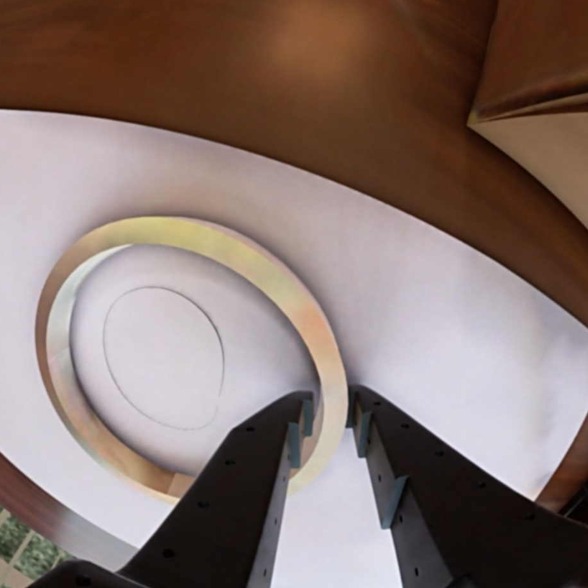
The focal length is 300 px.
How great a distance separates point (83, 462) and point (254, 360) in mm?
101

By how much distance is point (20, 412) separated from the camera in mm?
88

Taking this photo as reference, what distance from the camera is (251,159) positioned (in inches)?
2.47

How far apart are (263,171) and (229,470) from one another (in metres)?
0.06

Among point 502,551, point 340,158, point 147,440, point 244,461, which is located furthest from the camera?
point 147,440

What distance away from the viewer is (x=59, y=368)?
6.9cm

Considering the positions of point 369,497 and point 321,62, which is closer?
point 321,62

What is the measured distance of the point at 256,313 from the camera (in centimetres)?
7.2

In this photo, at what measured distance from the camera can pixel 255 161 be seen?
0.06 meters

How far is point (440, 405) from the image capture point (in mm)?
79

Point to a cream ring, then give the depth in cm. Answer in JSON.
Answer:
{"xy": [89, 425], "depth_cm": 7.6}

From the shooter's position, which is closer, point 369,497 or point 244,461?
point 244,461

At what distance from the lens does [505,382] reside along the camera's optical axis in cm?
7.7

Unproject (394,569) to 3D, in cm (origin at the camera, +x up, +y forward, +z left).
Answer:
(-16.2, 11.2, -5.9)

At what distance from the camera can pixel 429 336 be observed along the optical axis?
0.239ft

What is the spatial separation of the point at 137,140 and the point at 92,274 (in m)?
0.04

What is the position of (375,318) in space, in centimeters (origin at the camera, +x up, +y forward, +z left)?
(-0.6, 7.2, -2.0)

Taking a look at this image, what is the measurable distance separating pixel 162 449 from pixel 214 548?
0.07 meters
